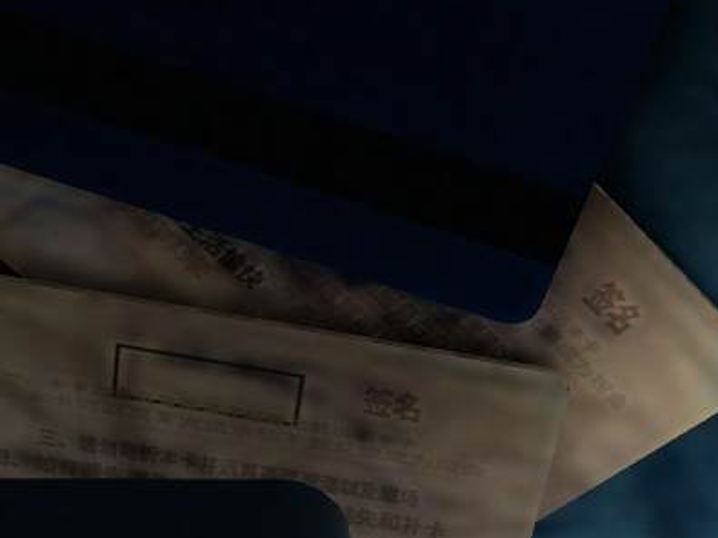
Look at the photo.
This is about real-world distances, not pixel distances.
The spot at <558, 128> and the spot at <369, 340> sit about 1.4 in from each other.
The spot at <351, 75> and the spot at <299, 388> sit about 1.6 in from each other.
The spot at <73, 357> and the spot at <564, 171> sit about 2.3 in from each other.
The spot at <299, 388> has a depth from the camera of 8.4 in.
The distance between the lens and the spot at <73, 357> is 8.4 in.
